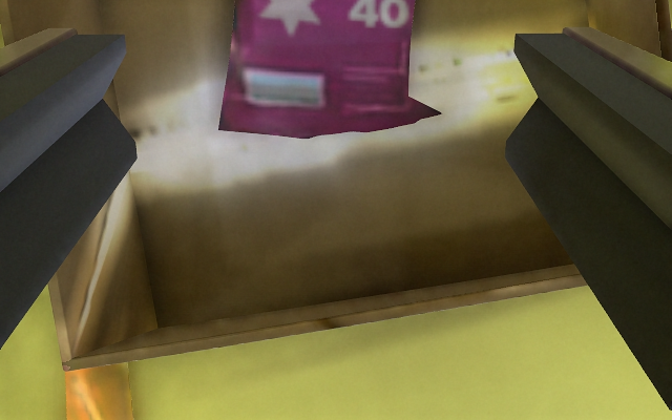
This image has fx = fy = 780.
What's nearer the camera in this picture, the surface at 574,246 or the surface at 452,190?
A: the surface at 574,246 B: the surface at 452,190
A
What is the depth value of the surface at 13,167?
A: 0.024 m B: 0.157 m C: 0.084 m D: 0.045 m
C
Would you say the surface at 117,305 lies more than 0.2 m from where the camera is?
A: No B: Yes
A
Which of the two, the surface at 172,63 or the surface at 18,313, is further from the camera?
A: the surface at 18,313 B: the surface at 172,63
B
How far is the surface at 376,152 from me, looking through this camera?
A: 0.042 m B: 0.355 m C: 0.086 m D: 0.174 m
D
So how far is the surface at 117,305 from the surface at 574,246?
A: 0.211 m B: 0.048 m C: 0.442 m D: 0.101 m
D
